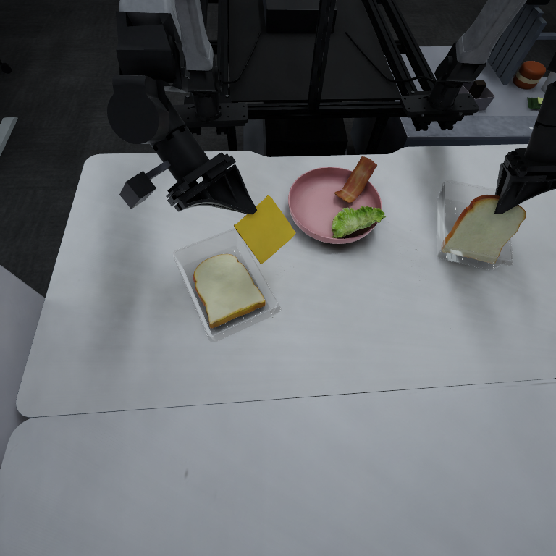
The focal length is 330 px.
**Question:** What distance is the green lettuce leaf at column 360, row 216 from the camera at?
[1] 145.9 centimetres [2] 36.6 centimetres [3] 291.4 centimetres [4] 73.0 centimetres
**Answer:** [4]

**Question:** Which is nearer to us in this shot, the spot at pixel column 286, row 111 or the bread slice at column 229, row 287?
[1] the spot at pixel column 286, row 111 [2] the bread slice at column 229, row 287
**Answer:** [2]

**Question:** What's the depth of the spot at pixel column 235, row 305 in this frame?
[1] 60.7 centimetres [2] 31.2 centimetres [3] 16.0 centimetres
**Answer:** [1]

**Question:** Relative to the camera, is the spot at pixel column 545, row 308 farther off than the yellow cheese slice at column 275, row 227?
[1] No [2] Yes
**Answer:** [2]

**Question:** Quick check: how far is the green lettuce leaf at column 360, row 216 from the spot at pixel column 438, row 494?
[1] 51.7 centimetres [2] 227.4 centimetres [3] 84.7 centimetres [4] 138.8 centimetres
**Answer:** [1]

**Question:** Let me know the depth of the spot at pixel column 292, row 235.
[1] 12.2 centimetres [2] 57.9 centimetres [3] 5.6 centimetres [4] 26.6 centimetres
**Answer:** [2]

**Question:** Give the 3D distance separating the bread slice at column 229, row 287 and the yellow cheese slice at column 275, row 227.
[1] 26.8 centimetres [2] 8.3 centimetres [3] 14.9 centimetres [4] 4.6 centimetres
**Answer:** [3]

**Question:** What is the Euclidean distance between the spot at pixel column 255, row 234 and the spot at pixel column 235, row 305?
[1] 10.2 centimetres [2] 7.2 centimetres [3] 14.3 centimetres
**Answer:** [3]

